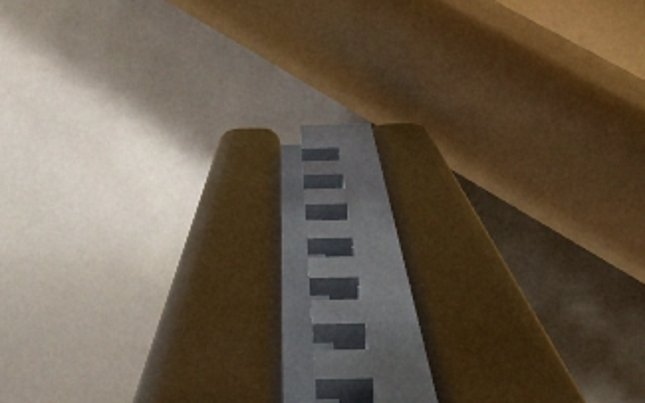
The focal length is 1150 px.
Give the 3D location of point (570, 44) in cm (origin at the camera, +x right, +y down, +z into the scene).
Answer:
(0.9, -0.6, 4.3)

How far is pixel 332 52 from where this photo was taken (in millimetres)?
68

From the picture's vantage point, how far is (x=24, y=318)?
5.20 inches

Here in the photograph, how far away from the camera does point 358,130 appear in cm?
6.5

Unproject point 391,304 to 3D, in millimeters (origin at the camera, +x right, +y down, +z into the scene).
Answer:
(3, 4, 45)

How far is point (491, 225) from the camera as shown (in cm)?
12.4

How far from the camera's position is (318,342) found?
44 millimetres

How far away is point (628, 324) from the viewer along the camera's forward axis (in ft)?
0.396

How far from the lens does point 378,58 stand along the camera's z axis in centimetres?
6.2

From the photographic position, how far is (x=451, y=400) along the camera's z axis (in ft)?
0.128

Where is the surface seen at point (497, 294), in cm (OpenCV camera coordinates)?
(0.7, 0.4, 4.6)

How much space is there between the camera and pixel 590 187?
0.062 metres

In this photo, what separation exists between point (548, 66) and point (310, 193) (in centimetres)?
1.5
